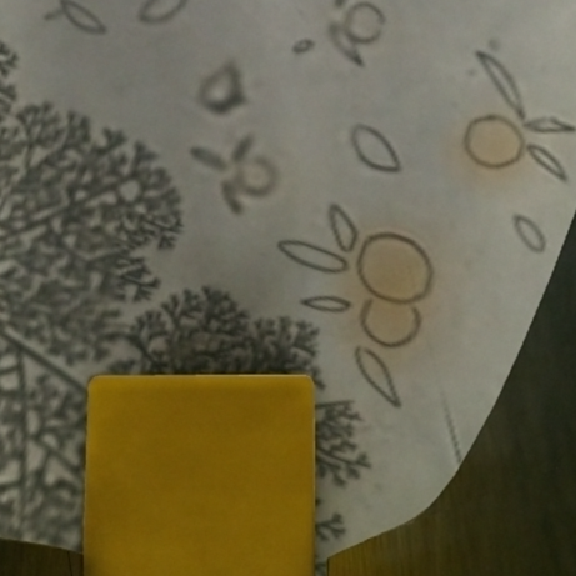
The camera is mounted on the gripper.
How far would I have to move to get from the yellow block near (208, 556) to the point at (136, 0) in a straight line?
a) 3.3 inches
b) 1.7 inches
a
From the camera, how far is the yellow block near (208, 556)?
a) 3.5 inches
b) 2.0 inches
c) 1.1 inches
a
does the point at (136, 0) exceed 10 inches in distance from the camera
a) Yes
b) No
b
Estimate, in the real 3D scene, the distance from the point at (205, 356) to the point at (91, 200).
a) 0.6 inches
b) 2.2 inches
c) 4.4 inches
d) 1.1 inches
d
What's the depth of the point at (497, 74) in this frame?
a) 2.5 inches
b) 4.9 inches
b
What distance separates the point at (516, 135) from the camera?
a) 4.9 inches
b) 9.7 inches
a
